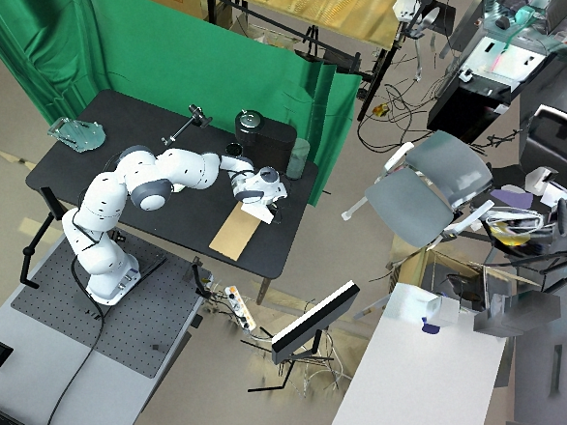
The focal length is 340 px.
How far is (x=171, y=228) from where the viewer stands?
158.0 centimetres

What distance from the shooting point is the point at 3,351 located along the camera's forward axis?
4.081ft

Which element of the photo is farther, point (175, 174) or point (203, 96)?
point (203, 96)

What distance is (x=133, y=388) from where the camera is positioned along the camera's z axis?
4.206 ft

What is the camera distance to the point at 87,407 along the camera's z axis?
48.82 inches

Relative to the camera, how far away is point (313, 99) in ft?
5.289

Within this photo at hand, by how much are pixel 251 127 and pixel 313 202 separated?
1000 millimetres

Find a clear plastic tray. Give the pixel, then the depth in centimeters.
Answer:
(86, 140), 170.7 centimeters

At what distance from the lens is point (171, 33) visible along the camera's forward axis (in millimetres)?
1560

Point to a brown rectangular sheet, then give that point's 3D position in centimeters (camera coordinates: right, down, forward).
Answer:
[229, 240], at (-25.2, 13.3, 157.4)

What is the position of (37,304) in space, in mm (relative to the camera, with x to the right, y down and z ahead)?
(-1000, 375, 1361)

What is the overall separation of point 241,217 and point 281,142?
409 millimetres

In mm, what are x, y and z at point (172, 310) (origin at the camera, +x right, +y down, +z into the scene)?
(-466, 412, 1411)

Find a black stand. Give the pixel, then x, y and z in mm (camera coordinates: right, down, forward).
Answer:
(198, 115), at (-408, -467, 1621)

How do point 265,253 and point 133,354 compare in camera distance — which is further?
point 265,253

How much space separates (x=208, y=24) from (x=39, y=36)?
892 mm

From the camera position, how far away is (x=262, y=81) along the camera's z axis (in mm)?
1602

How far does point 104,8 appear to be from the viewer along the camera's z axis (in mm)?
1611

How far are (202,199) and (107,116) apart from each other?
72.7cm

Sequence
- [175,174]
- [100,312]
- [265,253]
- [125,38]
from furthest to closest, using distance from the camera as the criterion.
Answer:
[125,38], [265,253], [100,312], [175,174]
